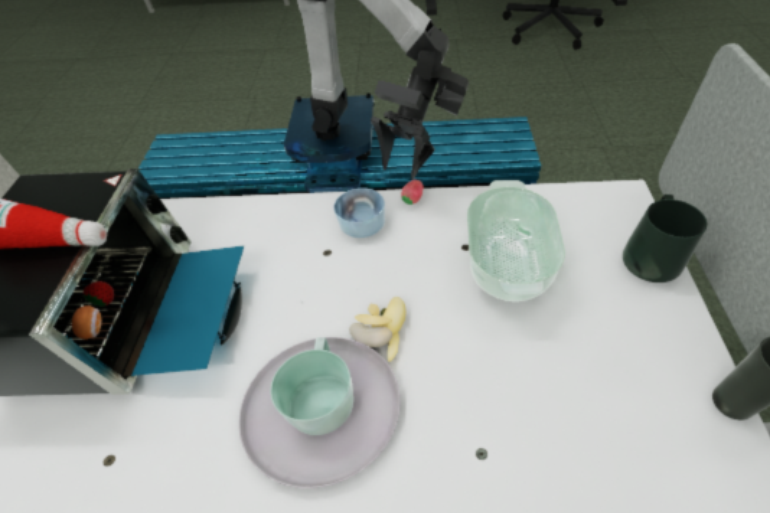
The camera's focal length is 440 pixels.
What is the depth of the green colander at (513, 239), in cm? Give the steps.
Physical size: about 19.1 cm
Opposite edges: (468, 243), (562, 236)
Size in the image = sqrt((562 - 468)^2 + (243 - 236)^2) = 94 px
Distance = focal length * physical size / size in the image = 440 * 19.1 / 94 = 89.4 cm
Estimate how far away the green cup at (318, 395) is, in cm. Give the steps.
Physical size: about 13.7 cm
Opposite edges: (289, 358), (341, 424)
Size in the image = sqrt((341 - 289)^2 + (424 - 358)^2) = 84 px
Distance = focal length * physical size / size in the image = 440 * 13.7 / 84 = 71.8 cm
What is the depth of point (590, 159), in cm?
206.8
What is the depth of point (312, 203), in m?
1.07
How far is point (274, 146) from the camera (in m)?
1.22
